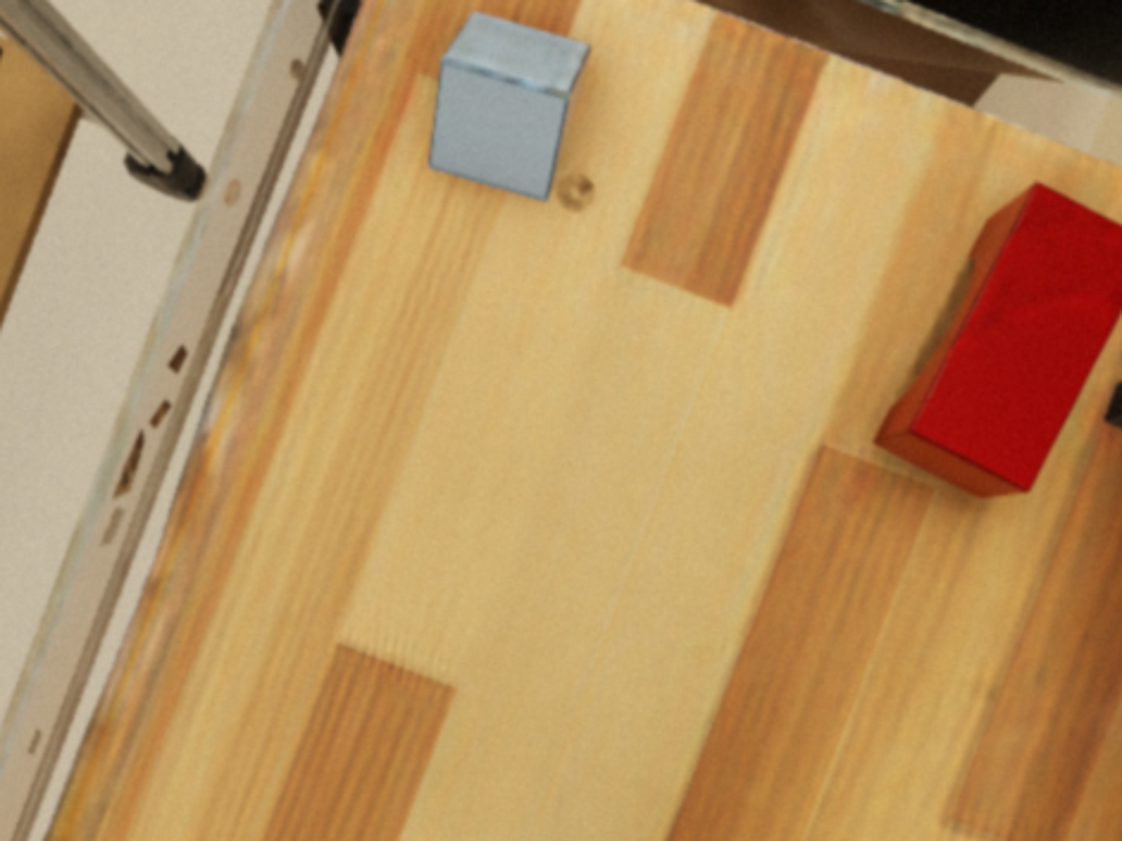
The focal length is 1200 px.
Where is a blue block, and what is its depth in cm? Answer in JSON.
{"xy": [522, 127], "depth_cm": 27.2}
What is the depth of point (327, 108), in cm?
28.5
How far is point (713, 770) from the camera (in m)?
0.287
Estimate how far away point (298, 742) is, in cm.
28.7
